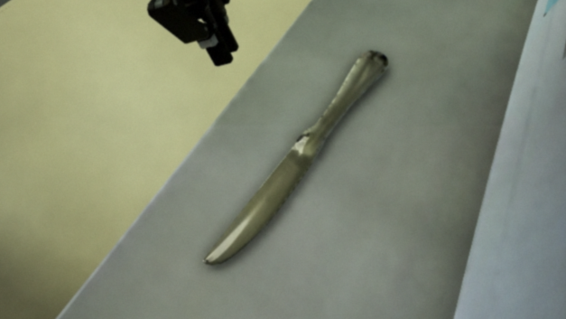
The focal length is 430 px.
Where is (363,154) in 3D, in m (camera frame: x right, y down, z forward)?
(0.056, -0.003, 0.300)

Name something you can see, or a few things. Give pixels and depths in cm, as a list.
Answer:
- table knife (264, 199): 26.9 cm

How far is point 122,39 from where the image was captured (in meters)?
1.53

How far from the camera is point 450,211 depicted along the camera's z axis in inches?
11.08

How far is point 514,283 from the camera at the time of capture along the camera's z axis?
0.17m

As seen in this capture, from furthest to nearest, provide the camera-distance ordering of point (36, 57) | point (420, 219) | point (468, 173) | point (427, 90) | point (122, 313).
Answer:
point (36, 57), point (427, 90), point (468, 173), point (420, 219), point (122, 313)

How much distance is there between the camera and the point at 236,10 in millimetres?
1681

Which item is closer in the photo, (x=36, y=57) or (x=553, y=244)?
(x=553, y=244)

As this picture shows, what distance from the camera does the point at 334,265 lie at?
0.830 feet

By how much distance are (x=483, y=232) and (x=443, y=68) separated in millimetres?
178

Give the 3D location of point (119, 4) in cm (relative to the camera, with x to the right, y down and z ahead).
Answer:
(-62.6, -59.2, 162.9)

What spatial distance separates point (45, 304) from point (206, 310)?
0.99m

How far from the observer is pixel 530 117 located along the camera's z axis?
0.791ft

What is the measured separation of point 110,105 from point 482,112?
1.26m

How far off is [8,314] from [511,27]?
1157 millimetres

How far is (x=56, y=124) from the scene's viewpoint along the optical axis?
1.30 meters

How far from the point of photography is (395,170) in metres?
0.29

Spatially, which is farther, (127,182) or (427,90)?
(127,182)
